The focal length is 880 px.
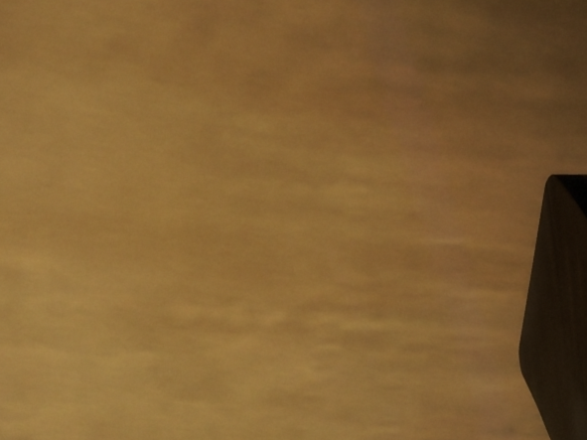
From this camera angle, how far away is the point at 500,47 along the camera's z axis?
145mm

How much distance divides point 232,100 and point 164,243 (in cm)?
2.7

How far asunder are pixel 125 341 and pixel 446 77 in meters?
0.070

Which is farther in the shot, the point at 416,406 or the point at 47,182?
the point at 416,406

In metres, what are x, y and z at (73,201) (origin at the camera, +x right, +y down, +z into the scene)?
(-0.036, -0.003, 0.141)

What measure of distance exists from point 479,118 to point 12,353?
0.290ft

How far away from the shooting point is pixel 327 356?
0.160 m

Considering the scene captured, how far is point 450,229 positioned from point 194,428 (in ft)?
0.191

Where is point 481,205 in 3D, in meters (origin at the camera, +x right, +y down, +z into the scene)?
(0.032, -0.003, 0.155)

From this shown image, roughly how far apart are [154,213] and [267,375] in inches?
1.48

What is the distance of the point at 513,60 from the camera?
5.76 inches

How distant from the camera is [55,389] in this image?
0.499 ft

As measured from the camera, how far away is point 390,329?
16.0 cm

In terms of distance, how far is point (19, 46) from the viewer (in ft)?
0.428

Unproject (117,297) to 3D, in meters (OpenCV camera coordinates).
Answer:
(-0.030, 0.013, 0.148)

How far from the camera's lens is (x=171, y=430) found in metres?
0.159

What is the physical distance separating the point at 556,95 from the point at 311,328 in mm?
58

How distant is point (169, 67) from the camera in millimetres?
136

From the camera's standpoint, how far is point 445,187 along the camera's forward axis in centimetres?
15.2

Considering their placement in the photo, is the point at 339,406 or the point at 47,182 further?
the point at 339,406
